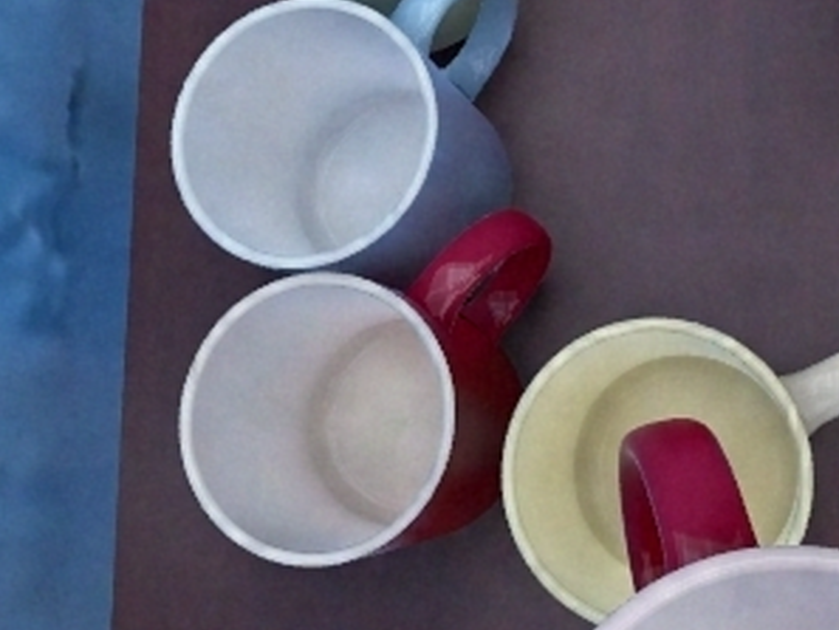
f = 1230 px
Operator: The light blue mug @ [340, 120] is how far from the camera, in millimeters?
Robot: 446 millimeters.
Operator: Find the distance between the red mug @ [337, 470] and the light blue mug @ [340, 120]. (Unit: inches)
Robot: Best guess: 4.9 inches.
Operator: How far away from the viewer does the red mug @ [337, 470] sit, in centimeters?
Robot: Approximately 42.5 centimeters.
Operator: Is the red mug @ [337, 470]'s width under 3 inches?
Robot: No.
